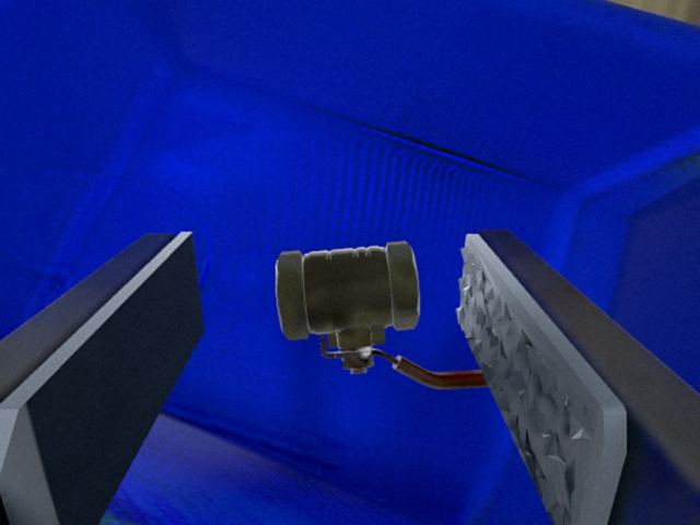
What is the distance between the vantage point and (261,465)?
0.177 m

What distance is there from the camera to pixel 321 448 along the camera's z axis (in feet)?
0.624

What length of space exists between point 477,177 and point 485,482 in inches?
4.75

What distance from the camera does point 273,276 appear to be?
20.9 centimetres

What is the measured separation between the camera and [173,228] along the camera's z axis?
21.6 cm

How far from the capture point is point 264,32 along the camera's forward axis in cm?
20.1

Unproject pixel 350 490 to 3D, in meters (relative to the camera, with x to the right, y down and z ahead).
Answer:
(0.000, 0.081, 0.182)

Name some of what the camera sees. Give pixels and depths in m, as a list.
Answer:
- ball valve (329, 302): 0.175 m

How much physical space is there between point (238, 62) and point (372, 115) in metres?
0.062

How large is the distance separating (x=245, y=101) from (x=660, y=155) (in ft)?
0.555

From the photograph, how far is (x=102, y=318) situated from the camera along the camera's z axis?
0.192ft

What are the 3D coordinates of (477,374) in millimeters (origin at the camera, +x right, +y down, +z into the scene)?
(45, 40, 180)

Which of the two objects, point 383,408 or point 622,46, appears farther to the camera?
point 383,408

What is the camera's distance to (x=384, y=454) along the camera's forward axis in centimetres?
18.9

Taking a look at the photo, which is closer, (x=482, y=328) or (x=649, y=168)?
(x=482, y=328)

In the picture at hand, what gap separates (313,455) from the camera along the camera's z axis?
18.9cm

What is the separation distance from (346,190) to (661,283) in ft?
0.405

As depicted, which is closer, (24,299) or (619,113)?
(619,113)
